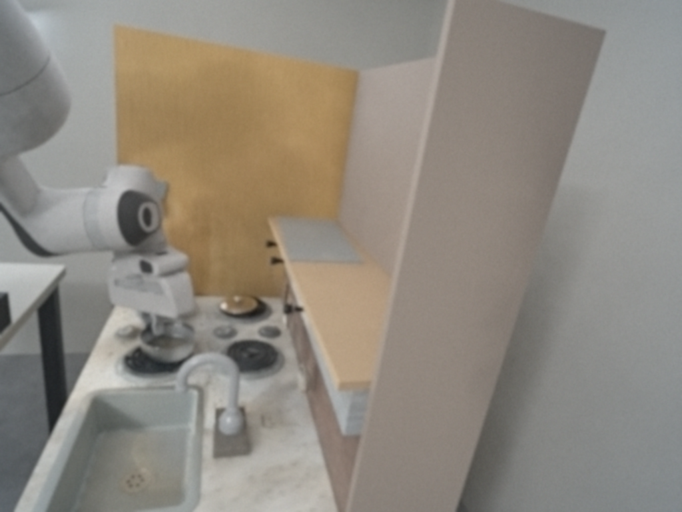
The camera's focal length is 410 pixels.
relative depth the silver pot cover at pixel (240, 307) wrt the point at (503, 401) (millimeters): -314
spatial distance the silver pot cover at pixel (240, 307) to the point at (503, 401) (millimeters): 845
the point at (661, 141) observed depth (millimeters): 840
